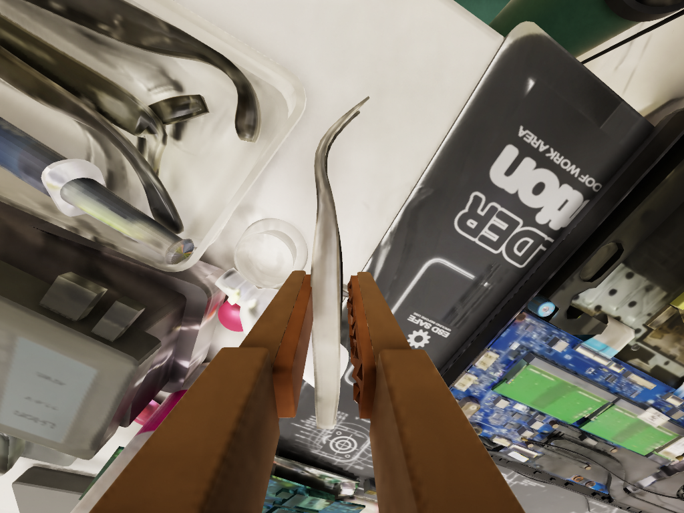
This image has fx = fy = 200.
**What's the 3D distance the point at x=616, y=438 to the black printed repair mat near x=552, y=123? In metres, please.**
0.227m

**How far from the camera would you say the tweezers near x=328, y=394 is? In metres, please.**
0.077m

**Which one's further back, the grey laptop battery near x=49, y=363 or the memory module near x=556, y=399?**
The memory module

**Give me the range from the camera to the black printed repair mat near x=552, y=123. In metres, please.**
0.094m

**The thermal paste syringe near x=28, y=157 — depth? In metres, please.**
0.080m

